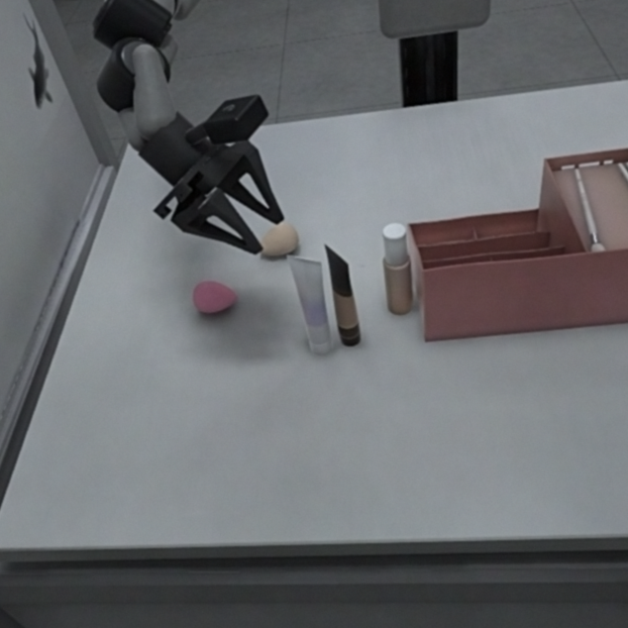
1. how far away is the pink makeup sponge at (216, 292) from the pink organizer box at (506, 294)
13.2 inches
2. For this image, determine the depth of the lotion tube at (313, 318).
28.7 inches
3. For the foundation tube at (342, 280) and the pink makeup sponge at (216, 292), which is farther from the camera?
the pink makeup sponge
4. I'd like the distance from the camera to the pink organizer box at (506, 294).
28.1 inches
